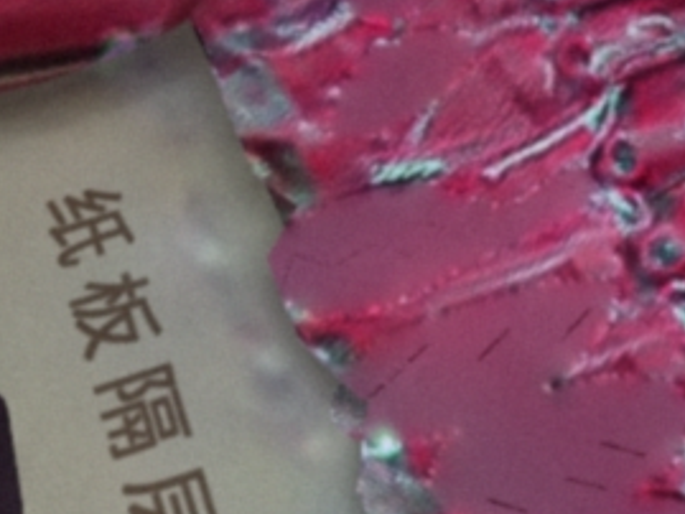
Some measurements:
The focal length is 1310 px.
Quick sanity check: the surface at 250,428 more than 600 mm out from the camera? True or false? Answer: false
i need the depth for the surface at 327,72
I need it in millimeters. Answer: About 442 mm from the camera.
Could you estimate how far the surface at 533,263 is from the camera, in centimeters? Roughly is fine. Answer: Around 41 cm.
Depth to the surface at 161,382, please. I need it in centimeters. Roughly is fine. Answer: The surface at 161,382 sits about 42 cm away.
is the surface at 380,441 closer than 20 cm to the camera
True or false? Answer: false
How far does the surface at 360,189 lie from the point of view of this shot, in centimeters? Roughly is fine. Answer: Its depth is about 43 cm.
